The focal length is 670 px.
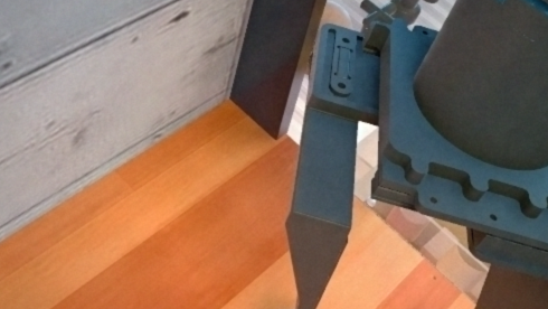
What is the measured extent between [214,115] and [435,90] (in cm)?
24.9

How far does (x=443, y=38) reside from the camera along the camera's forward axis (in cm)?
21.9

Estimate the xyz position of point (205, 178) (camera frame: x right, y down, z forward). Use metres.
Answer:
(-0.044, 0.015, 0.420)

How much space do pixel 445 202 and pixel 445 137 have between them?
0.95 inches

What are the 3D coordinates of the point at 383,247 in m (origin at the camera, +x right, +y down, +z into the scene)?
(0.068, 0.059, 0.419)

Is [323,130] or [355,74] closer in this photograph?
[323,130]

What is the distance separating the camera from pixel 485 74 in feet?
0.667

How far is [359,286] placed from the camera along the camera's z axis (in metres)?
0.400

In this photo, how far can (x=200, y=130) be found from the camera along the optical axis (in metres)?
0.442

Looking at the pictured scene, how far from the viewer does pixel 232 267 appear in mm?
388

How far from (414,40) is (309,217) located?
8.8cm

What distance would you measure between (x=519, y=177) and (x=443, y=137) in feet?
0.090

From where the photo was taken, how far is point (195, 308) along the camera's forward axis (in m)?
0.369

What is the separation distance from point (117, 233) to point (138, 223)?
0.013 metres

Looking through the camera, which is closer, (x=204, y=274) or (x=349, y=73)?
(x=349, y=73)

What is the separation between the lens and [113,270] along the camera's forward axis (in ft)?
1.217

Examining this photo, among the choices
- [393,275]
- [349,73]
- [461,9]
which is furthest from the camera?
[393,275]

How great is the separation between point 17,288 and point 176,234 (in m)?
0.093

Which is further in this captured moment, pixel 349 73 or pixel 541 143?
pixel 349 73

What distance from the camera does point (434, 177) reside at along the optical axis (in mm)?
217

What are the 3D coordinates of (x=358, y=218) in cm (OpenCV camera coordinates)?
(5.4, 4.1, 42.8)

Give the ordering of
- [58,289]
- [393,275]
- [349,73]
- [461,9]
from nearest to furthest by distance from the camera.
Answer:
[461,9], [349,73], [58,289], [393,275]

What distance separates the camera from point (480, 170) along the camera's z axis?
21.7 cm
